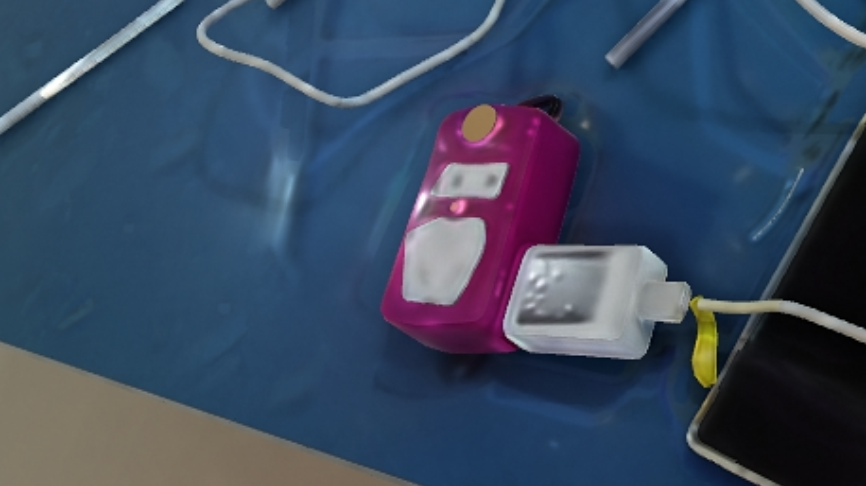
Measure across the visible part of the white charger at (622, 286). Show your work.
Physical size ≈ 4.2 cm
Opposite edges: (608, 357), (631, 245)
Size in pixels = sqrt((631 - 608)^2 + (357 - 245)^2) = 114 px
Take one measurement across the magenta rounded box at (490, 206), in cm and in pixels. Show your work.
Physical size ≈ 10.6 cm
Opposite edges: (443, 351), (526, 100)
Size in pixels = sqrt((526 - 443)^2 + (351 - 100)^2) = 264 px
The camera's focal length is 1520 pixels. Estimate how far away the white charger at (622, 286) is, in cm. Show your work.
Distance from the camera = focal length * physical size / size in pixels = 1520 * 4.2 / 114 = 56.0 cm
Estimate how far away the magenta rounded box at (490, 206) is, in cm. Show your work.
Distance from the camera = focal length * physical size / size in pixels = 1520 * 10.6 / 264 = 61.0 cm
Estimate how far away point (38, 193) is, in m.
0.839
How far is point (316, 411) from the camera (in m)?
0.658
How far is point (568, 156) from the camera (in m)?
0.614
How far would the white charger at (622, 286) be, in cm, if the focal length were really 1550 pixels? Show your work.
Distance from the camera = focal length * physical size / size in pixels = 1550 * 4.2 / 114 = 57.1 cm
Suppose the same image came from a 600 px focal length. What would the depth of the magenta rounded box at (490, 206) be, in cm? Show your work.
Distance from the camera = focal length * physical size / size in pixels = 600 * 10.6 / 264 = 24.1 cm
